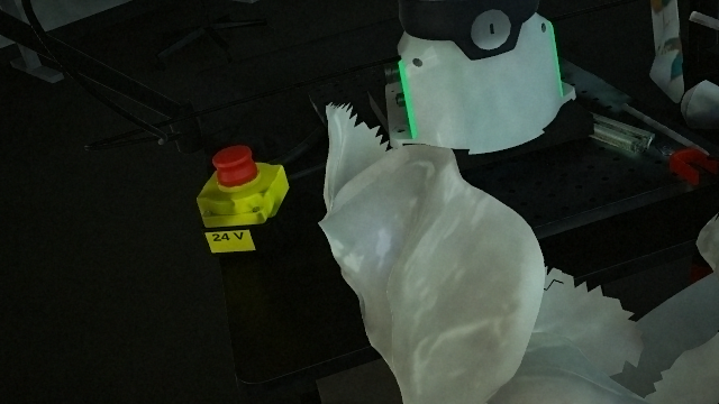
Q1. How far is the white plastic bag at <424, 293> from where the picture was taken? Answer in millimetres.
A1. 297

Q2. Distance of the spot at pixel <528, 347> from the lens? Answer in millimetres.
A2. 308

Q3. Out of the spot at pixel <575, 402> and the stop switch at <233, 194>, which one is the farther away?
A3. stop switch at <233, 194>

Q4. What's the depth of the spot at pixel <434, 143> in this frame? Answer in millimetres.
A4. 707

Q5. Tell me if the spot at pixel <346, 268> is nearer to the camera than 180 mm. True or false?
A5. False.

